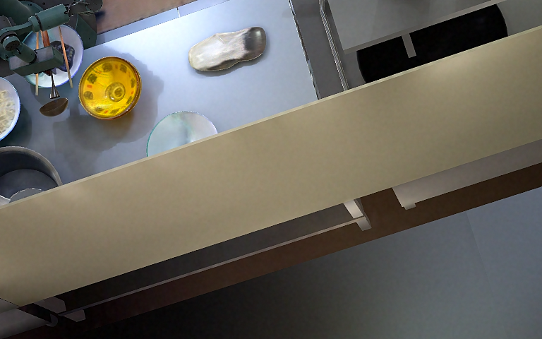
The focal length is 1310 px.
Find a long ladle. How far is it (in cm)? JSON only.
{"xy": [52, 109], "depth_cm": 424.5}
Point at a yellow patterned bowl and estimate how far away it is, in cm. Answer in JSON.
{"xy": [111, 82], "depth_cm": 429.9}
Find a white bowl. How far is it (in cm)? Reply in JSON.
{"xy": [8, 86], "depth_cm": 433.6}
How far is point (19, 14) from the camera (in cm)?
486.4
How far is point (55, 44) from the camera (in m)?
4.348
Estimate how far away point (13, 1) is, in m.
4.829
